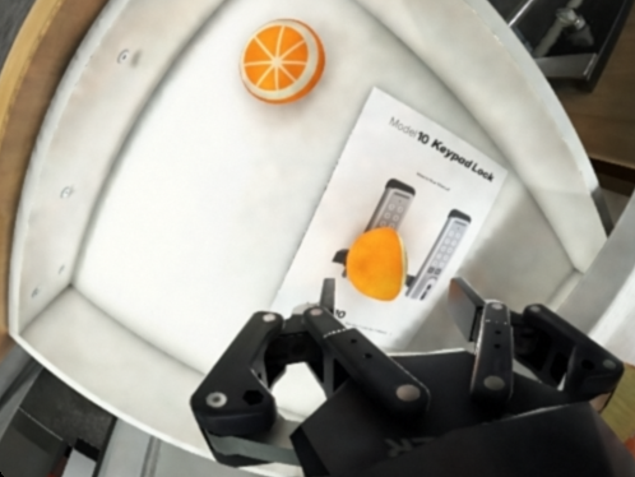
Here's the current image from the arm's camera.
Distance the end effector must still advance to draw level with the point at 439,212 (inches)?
about 3.5 inches
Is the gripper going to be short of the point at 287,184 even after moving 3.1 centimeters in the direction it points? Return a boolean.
true
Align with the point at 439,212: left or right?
right
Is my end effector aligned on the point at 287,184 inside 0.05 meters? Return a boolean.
false
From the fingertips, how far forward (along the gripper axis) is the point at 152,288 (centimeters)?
about 5.5 centimeters
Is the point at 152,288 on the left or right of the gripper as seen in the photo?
left
